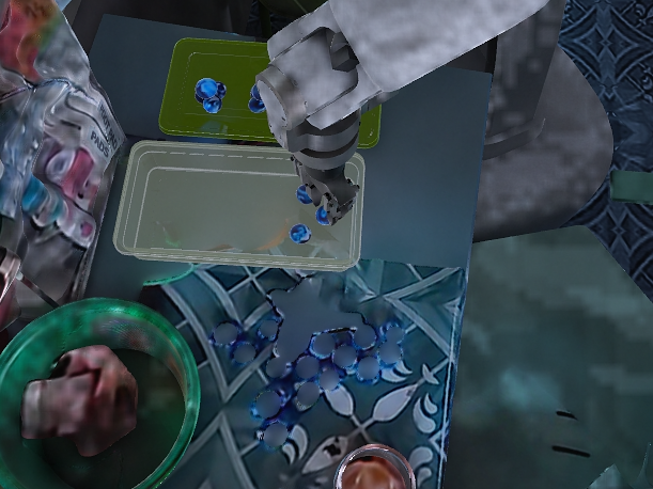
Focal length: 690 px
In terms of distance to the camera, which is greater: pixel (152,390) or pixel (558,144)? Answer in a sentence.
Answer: Of pixel (152,390) and pixel (558,144), the one with the larger depth is pixel (558,144).
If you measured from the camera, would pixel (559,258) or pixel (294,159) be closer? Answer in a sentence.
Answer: Of pixel (559,258) and pixel (294,159), nearest the camera position is pixel (294,159).
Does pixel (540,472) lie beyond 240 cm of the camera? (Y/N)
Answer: N.
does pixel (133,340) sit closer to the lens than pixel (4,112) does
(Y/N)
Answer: N.
